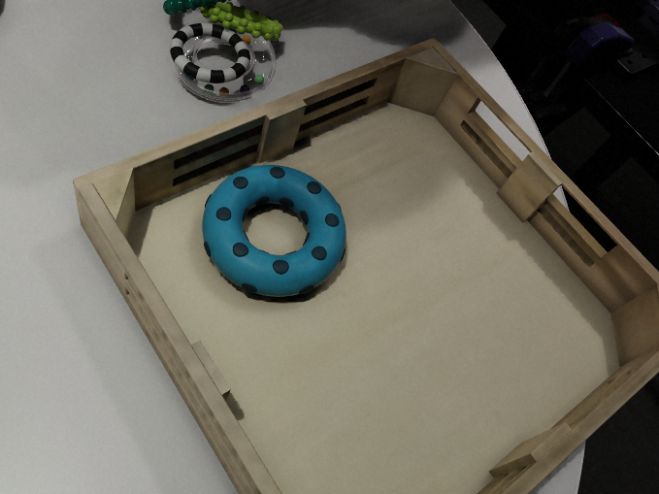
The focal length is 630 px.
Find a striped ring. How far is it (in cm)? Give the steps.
Pixel: (177, 52)
Opposite edges: (170, 53), (250, 53)
Apparent span = 250 - 170 = 80 px
Physical span ≈ 6.0 cm
Depth = focal length * physical span / apparent span = 630 * 6.0 / 80 = 47.2 cm
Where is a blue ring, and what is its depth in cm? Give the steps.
Pixel: (242, 197)
Opposite edges: (201, 230), (346, 230)
Apparent span = 346 - 201 = 145 px
Physical span ≈ 9.5 cm
Depth = focal length * physical span / apparent span = 630 * 9.5 / 145 = 41.3 cm
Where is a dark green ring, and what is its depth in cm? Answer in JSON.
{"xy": [184, 2], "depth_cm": 48.7}
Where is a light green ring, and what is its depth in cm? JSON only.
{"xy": [238, 21], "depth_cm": 48.7}
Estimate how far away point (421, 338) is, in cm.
41.9
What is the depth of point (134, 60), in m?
0.498
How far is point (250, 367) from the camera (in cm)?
38.6
